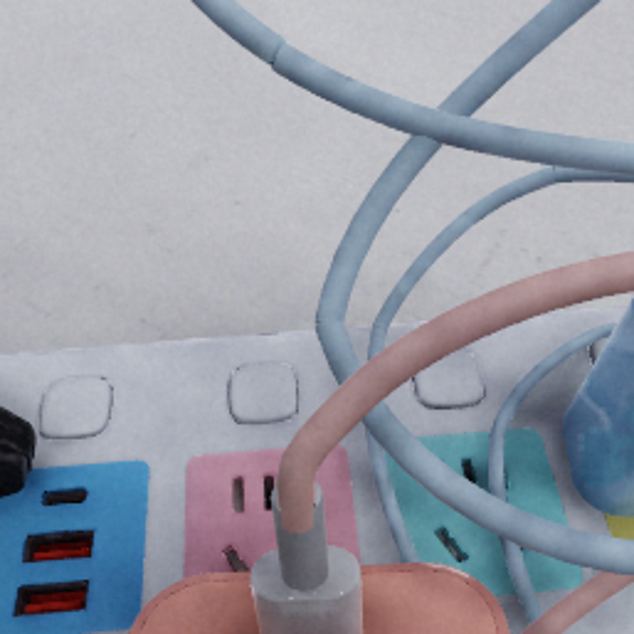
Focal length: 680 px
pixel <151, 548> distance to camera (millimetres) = 132
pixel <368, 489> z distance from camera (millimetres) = 139
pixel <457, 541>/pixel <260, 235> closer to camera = pixel <457, 541>
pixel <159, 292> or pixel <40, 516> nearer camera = pixel <40, 516>
